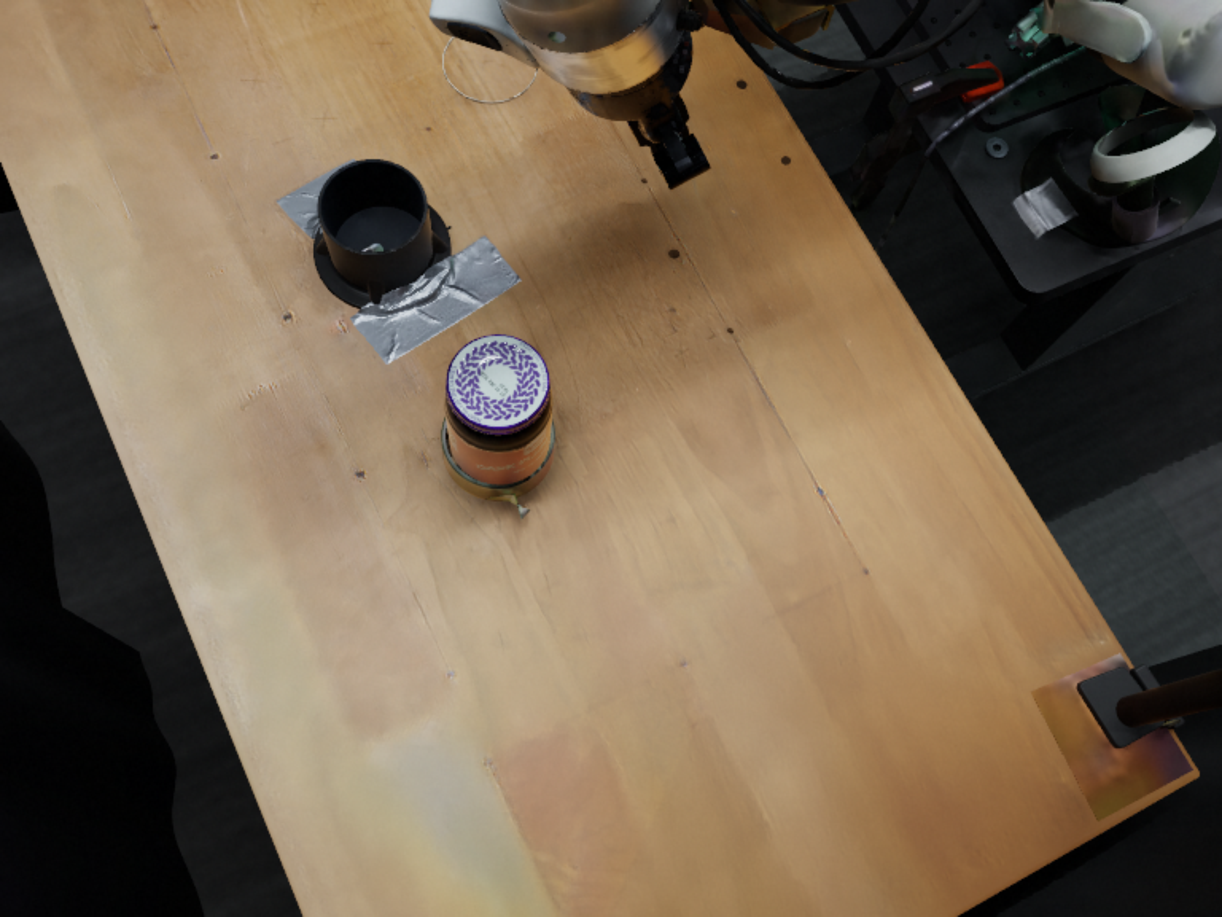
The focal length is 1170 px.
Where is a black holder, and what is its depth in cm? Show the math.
Pixel: (344, 207)
Opposite edges: (331, 175), (408, 284)
Size in the image = √((408 - 331)² + (284 - 175)²) = 133 px
Actual size ≈ 9.6 cm
Depth = focal length × actual size / size in the image = 1170 × 9.6 / 133 = 84.5 cm
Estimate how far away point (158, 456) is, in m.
0.846
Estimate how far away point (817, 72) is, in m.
2.052
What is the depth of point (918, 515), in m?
0.879
